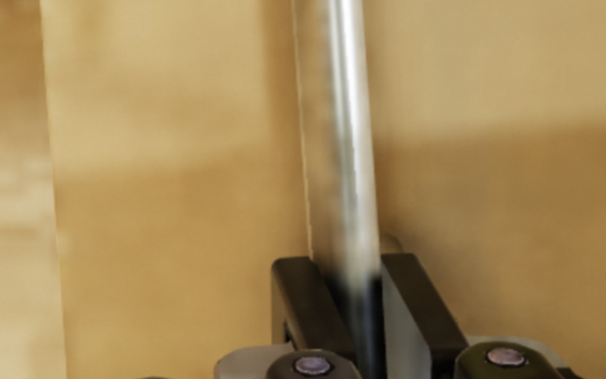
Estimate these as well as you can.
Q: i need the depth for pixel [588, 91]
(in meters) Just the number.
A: 0.173
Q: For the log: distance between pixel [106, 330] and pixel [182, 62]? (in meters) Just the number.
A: 0.060
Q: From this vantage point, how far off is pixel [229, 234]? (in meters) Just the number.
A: 0.197
